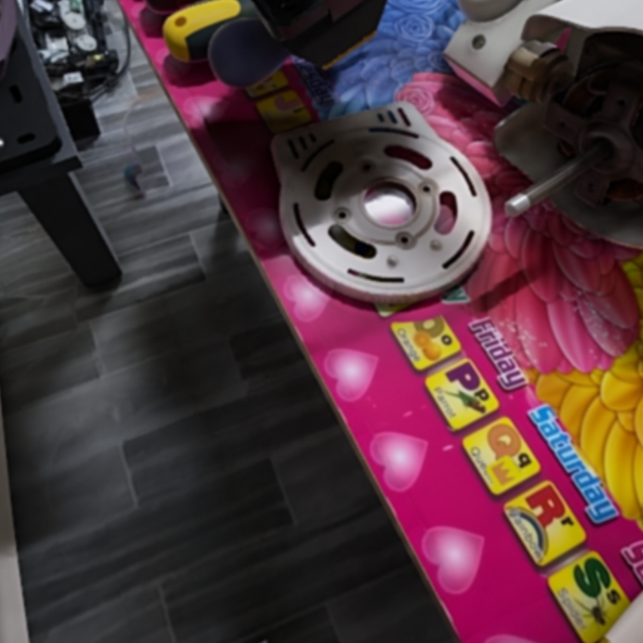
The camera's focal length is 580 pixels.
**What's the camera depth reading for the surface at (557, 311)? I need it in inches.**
Estimated at 12.5in.

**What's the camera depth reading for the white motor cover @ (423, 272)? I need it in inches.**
Estimated at 12.2in.

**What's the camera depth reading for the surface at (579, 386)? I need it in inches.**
Estimated at 12.0in.

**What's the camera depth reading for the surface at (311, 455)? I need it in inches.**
Estimated at 22.9in.

